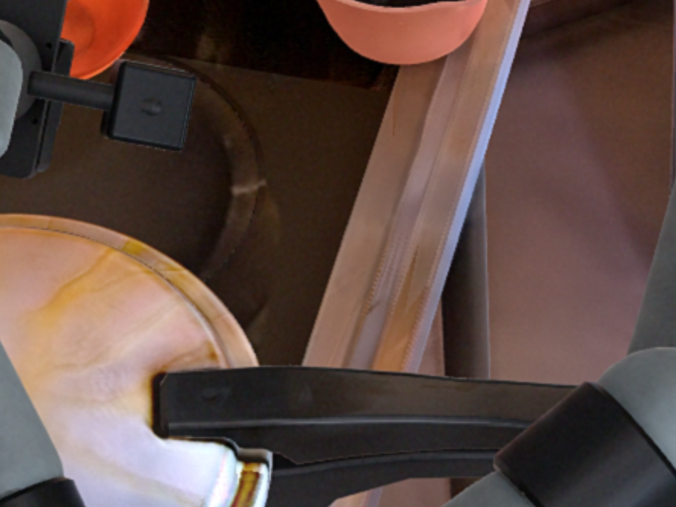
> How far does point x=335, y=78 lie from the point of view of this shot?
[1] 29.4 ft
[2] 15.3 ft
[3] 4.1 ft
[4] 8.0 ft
4
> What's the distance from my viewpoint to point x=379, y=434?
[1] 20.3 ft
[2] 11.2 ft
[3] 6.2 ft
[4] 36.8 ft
3
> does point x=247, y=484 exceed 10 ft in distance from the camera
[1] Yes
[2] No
2
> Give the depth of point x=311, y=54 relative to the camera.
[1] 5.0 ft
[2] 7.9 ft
2
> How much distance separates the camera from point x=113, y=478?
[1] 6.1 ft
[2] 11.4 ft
1
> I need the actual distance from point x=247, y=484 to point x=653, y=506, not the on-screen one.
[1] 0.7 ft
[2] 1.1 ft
2
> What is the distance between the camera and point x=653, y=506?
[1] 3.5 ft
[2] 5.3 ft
2
